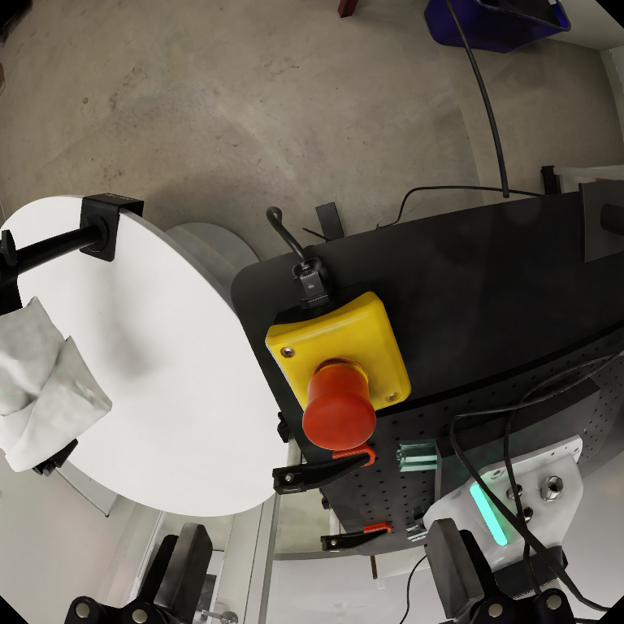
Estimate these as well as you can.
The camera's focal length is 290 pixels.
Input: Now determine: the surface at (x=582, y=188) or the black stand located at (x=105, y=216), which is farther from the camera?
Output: black stand located at (x=105, y=216)
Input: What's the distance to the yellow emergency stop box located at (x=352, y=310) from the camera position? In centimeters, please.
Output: 16.1
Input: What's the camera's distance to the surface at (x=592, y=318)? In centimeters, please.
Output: 21.3
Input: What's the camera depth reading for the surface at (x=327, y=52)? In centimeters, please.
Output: 73.2
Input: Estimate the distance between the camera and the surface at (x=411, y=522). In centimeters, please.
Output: 34.4
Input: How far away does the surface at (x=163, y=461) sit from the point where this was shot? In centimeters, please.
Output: 55.1
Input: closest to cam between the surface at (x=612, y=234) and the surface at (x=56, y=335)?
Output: surface at (x=612, y=234)
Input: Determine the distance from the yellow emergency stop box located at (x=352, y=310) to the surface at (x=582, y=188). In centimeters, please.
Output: 23.9
